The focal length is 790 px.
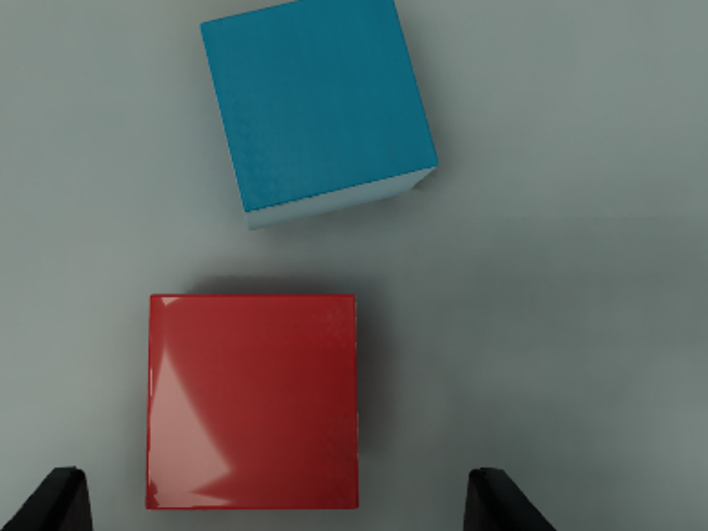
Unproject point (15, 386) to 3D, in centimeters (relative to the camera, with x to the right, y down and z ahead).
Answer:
(-8.0, 2.8, 18.2)

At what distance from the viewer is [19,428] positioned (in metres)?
0.18

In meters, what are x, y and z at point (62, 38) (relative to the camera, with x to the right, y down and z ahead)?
(-0.073, -0.056, 0.187)

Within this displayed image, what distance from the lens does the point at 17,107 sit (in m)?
0.18

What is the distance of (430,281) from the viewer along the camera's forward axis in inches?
7.66

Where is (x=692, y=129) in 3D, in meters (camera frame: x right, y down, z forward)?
(0.083, -0.034, 0.204)

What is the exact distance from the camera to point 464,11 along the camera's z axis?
0.20m

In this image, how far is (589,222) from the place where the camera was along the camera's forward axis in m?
0.20

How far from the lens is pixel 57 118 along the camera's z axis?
0.19m

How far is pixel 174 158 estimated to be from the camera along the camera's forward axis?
189 mm

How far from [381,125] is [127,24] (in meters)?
0.08

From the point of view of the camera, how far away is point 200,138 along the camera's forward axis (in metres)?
0.19

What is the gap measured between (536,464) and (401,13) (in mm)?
113

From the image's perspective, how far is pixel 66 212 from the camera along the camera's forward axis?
18.5 cm
